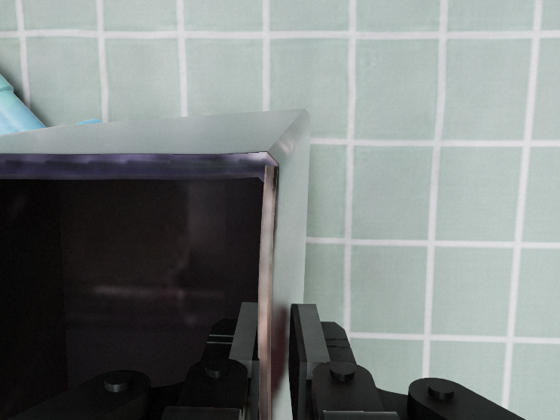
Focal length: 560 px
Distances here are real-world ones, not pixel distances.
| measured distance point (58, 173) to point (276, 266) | 51 mm |
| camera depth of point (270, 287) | 117 mm |
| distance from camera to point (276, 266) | 128 mm |
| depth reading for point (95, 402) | 100 mm |
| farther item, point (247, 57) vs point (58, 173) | Point (247, 57) |
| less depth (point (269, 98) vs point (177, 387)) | Point (177, 387) |
